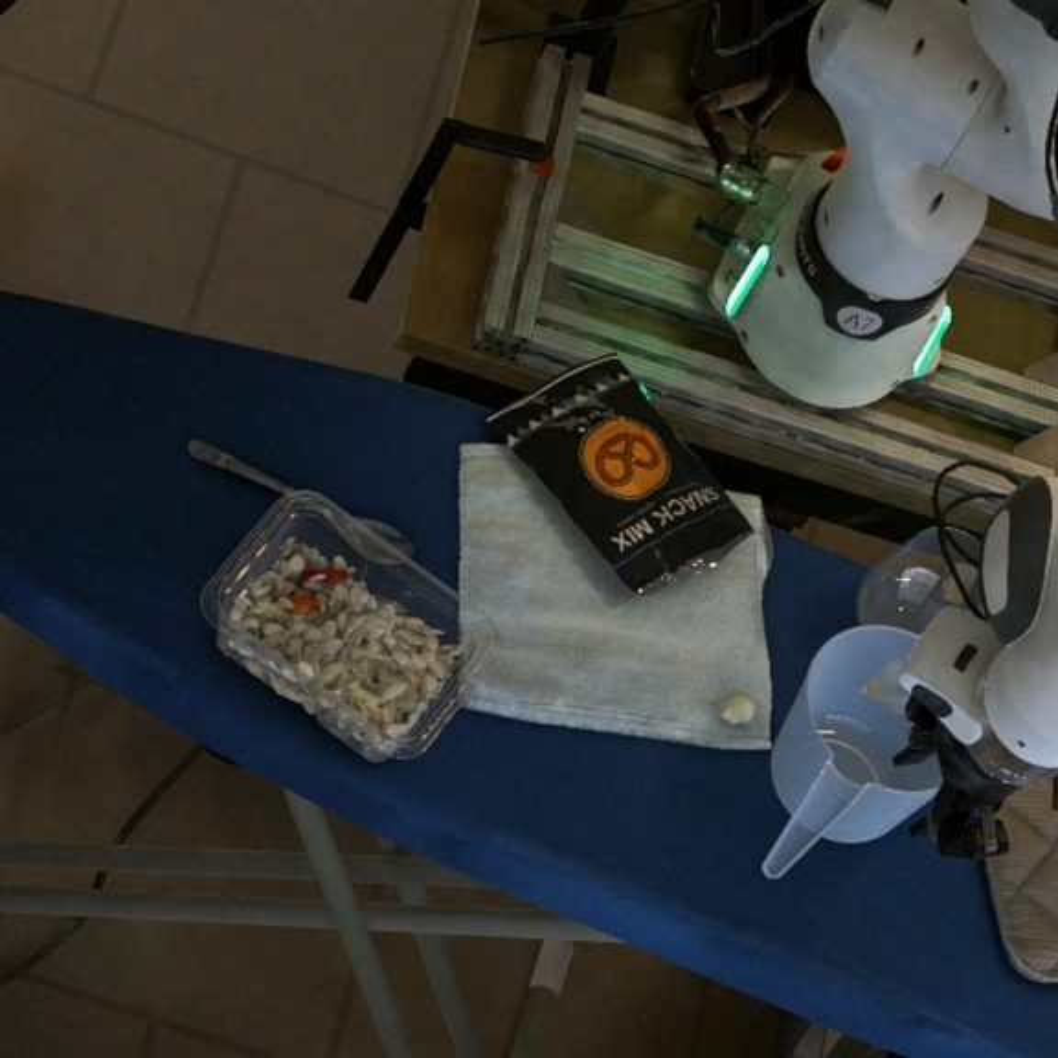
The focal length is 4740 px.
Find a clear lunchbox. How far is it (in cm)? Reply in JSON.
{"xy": [382, 574], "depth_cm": 331.2}
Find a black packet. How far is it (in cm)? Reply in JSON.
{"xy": [630, 482], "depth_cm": 344.4}
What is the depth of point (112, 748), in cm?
426.0
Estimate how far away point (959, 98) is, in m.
3.324
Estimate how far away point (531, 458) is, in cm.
344.8
